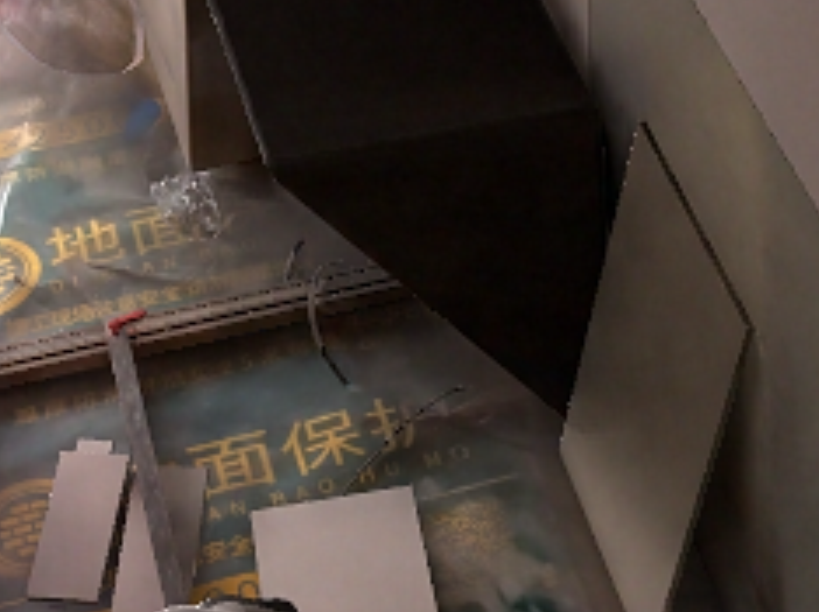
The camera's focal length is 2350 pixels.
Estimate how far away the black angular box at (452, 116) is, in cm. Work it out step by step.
True span ≈ 42.1 cm
Edges: (294, 196), (570, 58)
Apparent span = √((570 - 294)² + (196 - 58)²) = 309 px
Depth = focal length × true span / apparent span = 2350 × 42.1 / 309 = 320.2 cm
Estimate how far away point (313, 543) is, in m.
3.180
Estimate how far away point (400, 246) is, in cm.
307.2
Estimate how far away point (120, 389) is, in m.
3.363
